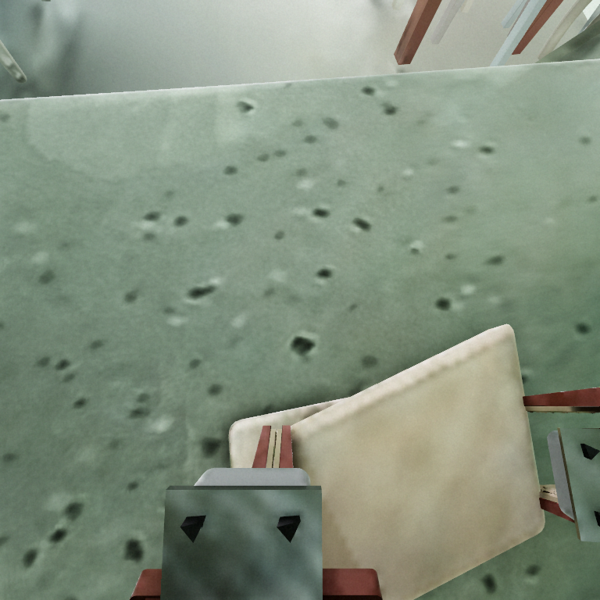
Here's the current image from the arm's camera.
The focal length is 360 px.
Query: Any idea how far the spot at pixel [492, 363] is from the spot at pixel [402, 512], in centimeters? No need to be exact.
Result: Around 8 cm
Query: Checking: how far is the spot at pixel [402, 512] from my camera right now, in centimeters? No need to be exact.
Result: Around 15 cm
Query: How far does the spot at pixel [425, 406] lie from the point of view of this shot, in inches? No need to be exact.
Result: Around 6 in
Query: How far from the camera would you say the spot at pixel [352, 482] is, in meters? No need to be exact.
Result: Around 0.15 m
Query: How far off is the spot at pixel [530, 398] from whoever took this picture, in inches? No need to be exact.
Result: Around 7 in
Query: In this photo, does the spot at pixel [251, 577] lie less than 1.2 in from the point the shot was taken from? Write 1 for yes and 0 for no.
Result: 0
